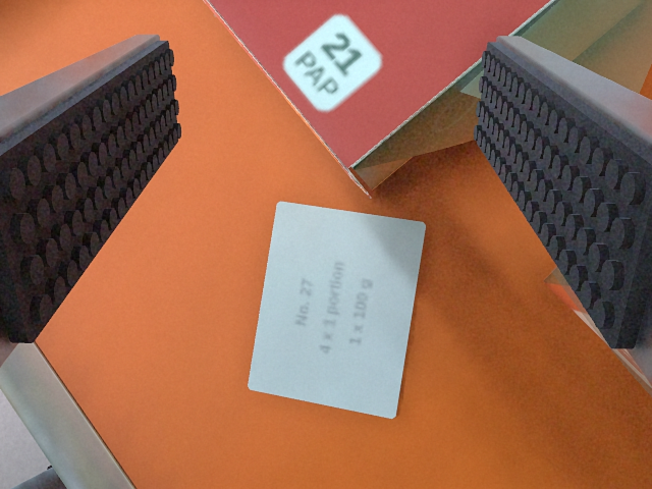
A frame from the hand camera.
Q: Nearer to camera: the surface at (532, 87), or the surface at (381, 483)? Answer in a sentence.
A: Comparing the surface at (532, 87) with the surface at (381, 483), the nearer to the camera is the surface at (532, 87).
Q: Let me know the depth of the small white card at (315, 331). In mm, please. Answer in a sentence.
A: The camera depth at the small white card at (315, 331) is 203 mm.
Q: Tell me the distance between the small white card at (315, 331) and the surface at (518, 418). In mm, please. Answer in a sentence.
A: The distance separating the small white card at (315, 331) and the surface at (518, 418) is roughly 67 mm.
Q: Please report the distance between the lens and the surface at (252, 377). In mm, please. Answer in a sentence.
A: From where the picture was taken, the surface at (252, 377) is about 206 mm away.
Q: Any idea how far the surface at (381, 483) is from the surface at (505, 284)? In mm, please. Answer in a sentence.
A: A string stretched from the surface at (381, 483) to the surface at (505, 284) would measure 73 mm.
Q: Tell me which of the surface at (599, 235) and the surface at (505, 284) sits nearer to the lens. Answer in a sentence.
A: Between the surface at (599, 235) and the surface at (505, 284), the one closer to the camera is the surface at (599, 235).
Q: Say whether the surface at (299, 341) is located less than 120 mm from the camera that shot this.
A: no
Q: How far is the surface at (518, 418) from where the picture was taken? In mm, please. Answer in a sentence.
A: Judging by eye, the surface at (518, 418) is 193 mm from the camera.
